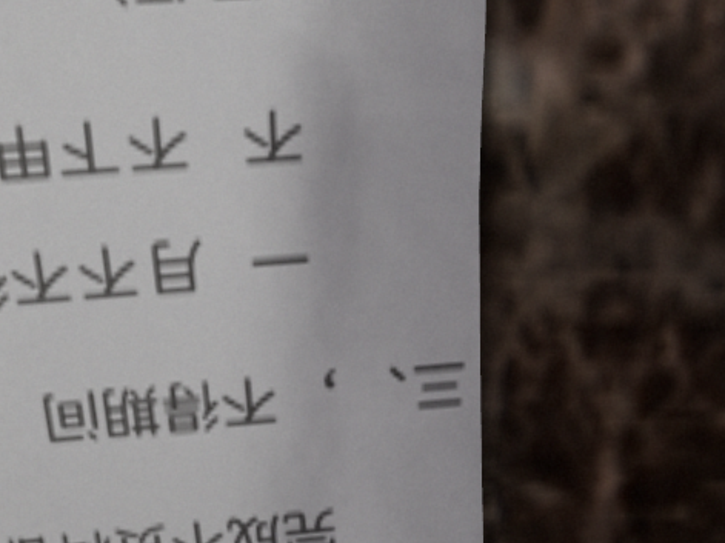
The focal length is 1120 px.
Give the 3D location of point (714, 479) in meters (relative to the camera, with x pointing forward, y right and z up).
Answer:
(0.075, 0.024, -0.014)

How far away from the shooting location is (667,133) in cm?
6.7

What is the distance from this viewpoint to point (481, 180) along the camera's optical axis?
0.218 ft

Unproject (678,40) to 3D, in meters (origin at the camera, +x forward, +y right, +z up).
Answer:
(0.065, 0.018, 0.013)

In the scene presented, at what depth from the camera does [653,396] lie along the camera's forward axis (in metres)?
0.072

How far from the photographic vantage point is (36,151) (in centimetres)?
6.1

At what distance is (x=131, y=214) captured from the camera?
62 mm

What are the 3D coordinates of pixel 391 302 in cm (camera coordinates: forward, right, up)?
(6.5, 0.2, -0.2)

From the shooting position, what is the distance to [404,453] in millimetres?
68

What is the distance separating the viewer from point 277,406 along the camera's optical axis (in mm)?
67

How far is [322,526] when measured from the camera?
2.73 inches

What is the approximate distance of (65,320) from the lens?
6.4 cm
